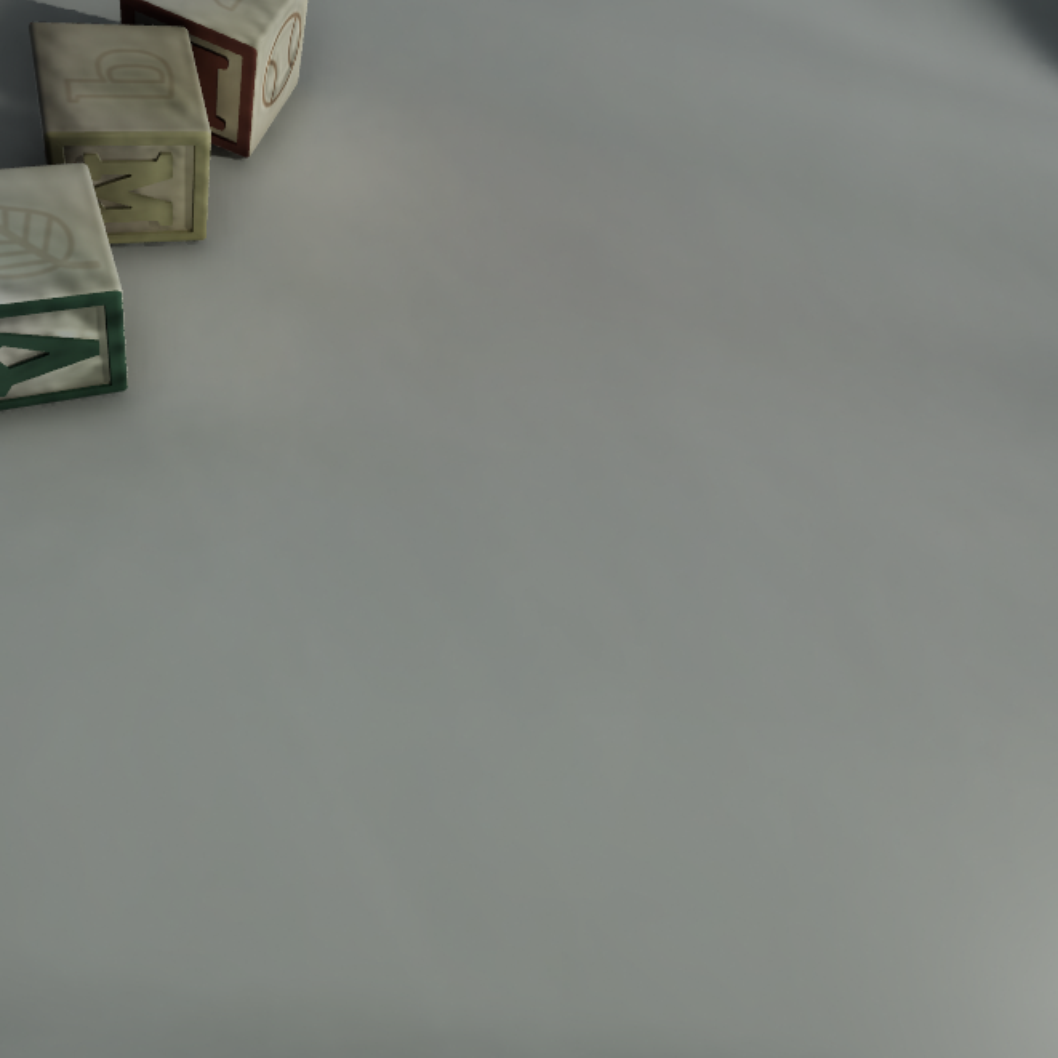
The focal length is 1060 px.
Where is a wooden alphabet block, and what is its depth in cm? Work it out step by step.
Pixel: (152, 189)
Opposite edges: (117, 24), (125, 243)
Size in pixels = sqrt((125 - 117)^2 + (243 - 24)^2) = 219 px
Real size: about 4.2 cm
Depth = focal length * real size / size in pixels = 1060 * 4.2 / 219 = 20.3 cm
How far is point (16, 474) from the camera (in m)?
0.191
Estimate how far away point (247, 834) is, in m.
0.172
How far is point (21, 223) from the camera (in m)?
0.181
